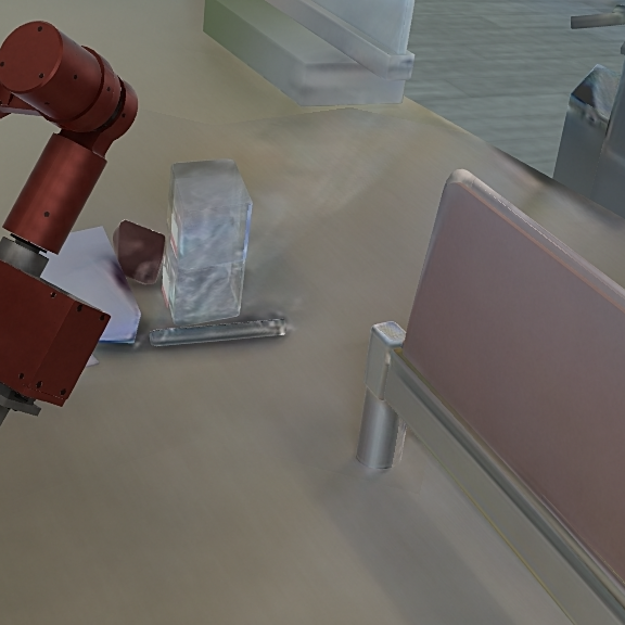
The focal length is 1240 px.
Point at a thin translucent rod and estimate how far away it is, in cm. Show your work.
Position in the image: (166, 336)
Endpoints: (149, 338), (286, 326)
Apparent size = √((286 - 149)² + (338 - 326)²) = 138 px
Real size ≈ 14.5 cm
Depth = focal length · real size / apparent size = 1240 · 14.5 / 138 = 130.3 cm
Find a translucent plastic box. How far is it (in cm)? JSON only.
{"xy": [208, 253], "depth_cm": 129.5}
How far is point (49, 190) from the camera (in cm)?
88.7
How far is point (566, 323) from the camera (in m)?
0.87
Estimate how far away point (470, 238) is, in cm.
96.1
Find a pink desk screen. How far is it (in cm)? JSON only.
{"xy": [534, 364], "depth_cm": 90.6}
